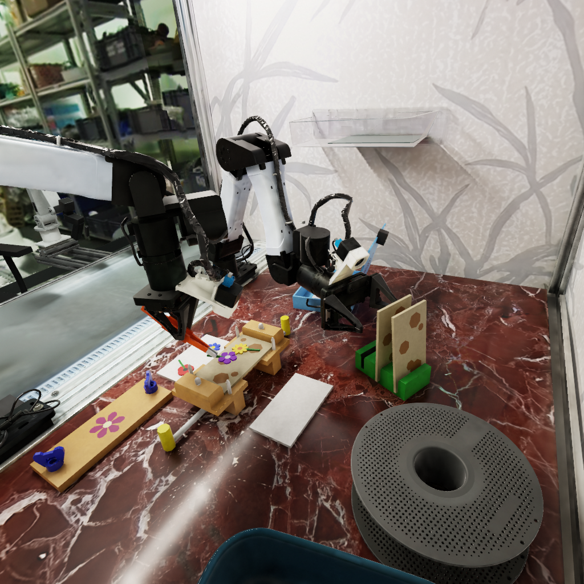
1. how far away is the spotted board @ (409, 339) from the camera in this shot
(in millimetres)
590 millimetres
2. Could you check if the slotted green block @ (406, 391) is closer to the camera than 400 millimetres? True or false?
false
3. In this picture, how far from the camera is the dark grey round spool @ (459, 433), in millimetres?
461 millimetres
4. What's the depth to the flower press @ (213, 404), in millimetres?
568 millimetres
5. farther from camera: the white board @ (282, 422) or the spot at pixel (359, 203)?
the spot at pixel (359, 203)
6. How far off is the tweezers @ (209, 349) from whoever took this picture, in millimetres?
621 millimetres
